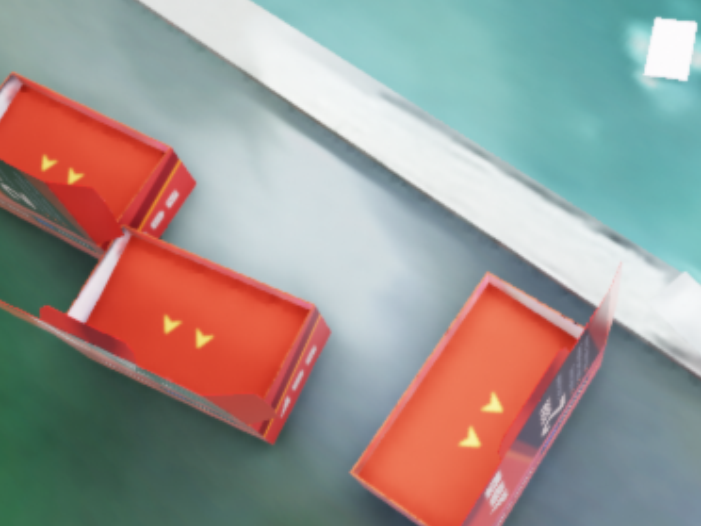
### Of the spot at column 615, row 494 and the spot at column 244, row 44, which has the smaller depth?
the spot at column 615, row 494

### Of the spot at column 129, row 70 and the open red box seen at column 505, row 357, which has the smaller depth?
the open red box seen at column 505, row 357

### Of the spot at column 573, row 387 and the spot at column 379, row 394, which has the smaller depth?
the spot at column 573, row 387

